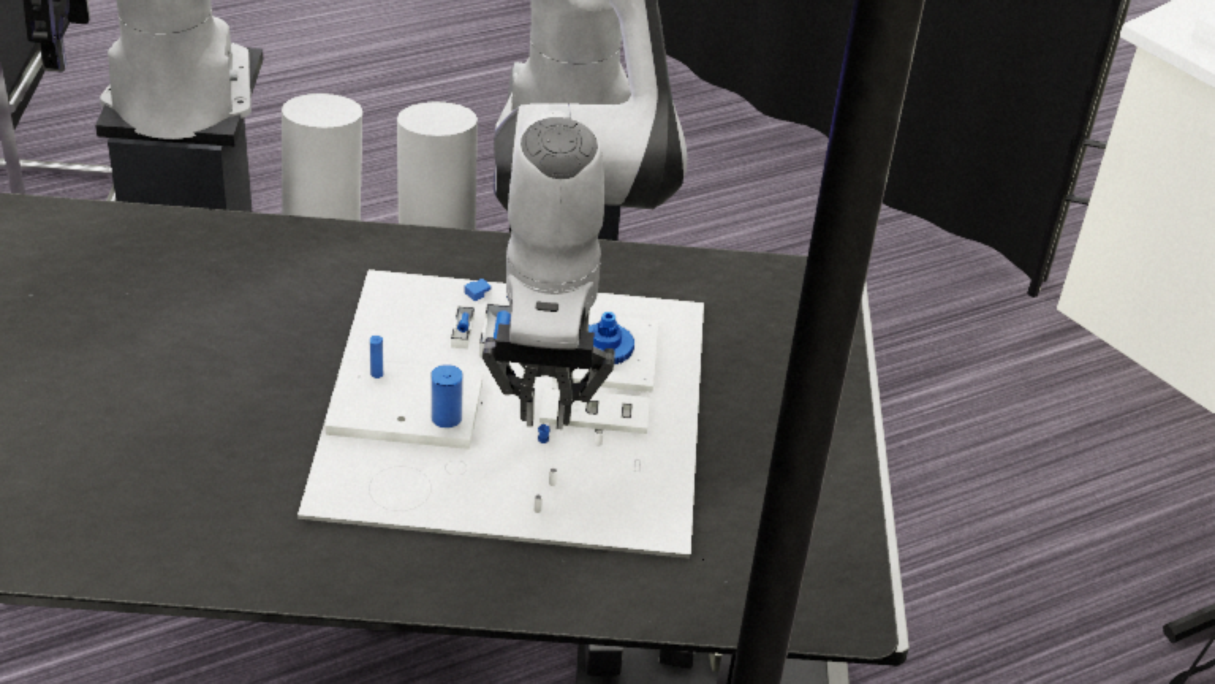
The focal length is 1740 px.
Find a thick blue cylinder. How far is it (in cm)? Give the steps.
Position in the image: (451, 388)
Edges: (446, 364), (446, 427)
Span in the image = 427 - 364 = 63 px
True span ≈ 6.6 cm
Depth = focal length · true span / span in the image = 1740 · 6.6 / 63 = 182.3 cm
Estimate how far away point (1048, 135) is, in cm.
310.2
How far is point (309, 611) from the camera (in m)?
1.614
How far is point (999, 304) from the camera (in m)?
3.217
